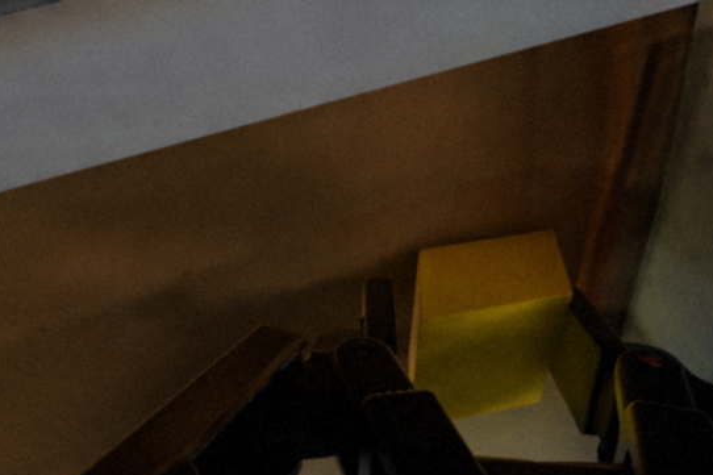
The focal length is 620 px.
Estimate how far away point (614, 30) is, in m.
0.136
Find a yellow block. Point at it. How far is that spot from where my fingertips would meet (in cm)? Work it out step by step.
Where the fingertips would meet: pixel (466, 310), depth: about 17.0 cm
Yellow block: pixel (522, 279), depth: about 15.3 cm
Ahead = object depth - fingertip depth = 15.3 - 17.0 = -1.7 cm
Right of the fingertips: about 1.0 cm
Down from the fingertips: about -0.8 cm
Straight-line distance = sqrt(ahead^2 + right^2 + down^2) = sqrt((-1.7)^2 + 1.0^2 + (-0.8)^2) = 2.1 cm
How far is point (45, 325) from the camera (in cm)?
14.7
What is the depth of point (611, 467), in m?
0.096
